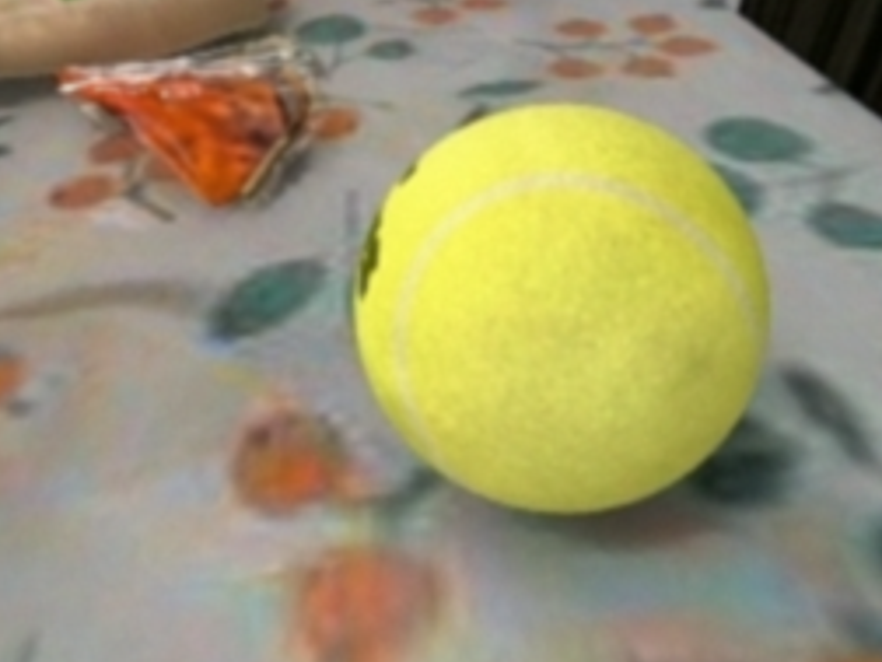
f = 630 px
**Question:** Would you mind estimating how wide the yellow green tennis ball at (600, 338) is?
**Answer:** I'd estimate 0.058 metres.

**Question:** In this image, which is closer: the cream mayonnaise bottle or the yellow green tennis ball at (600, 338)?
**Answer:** The yellow green tennis ball is nearer.

